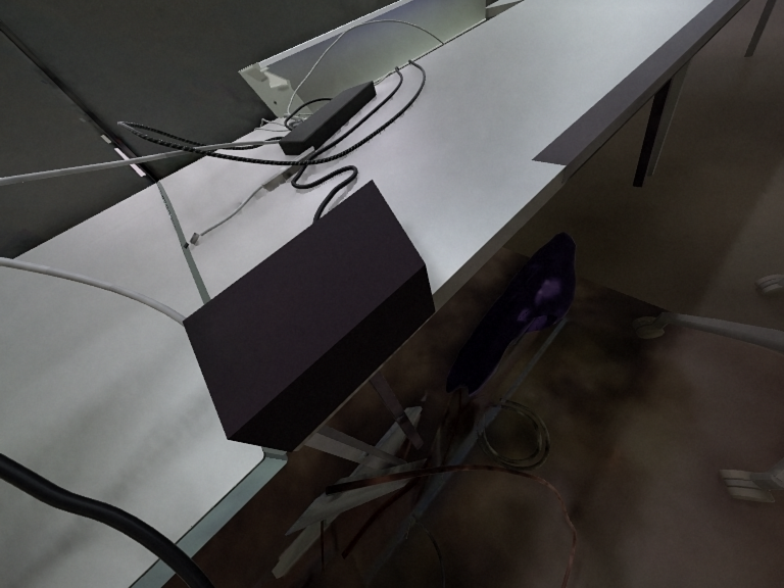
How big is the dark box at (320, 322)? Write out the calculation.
True size ≈ 13.2 cm
Edge pixels: (213, 403), (417, 251)
Size in pixels = √((417 - 213)² + (403 - 251)²) = 254 px
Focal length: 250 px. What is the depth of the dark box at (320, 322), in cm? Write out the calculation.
Depth = focal length · true size / size in pixels = 250 · 13.2 / 254 = 13.0 cm
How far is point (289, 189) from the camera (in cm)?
38.0
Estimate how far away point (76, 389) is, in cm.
22.7
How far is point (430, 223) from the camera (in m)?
0.244
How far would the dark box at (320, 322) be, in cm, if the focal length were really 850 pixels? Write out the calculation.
Depth = focal length · true size / size in pixels = 850 · 13.2 / 254 = 44.2 cm
